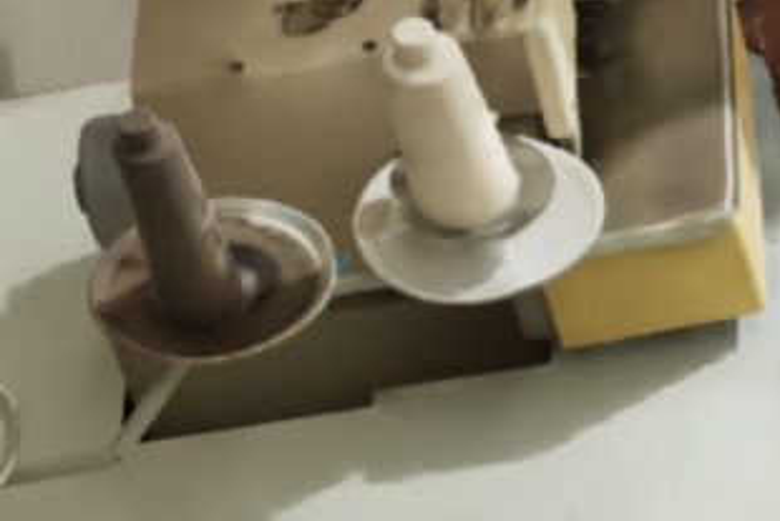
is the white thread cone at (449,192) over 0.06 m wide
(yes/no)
No.
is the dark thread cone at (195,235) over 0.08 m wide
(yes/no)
No.
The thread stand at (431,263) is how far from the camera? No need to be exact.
It's about 2.0 m away.
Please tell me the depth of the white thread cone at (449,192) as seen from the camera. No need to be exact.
The camera is 2.0 m from the white thread cone at (449,192).
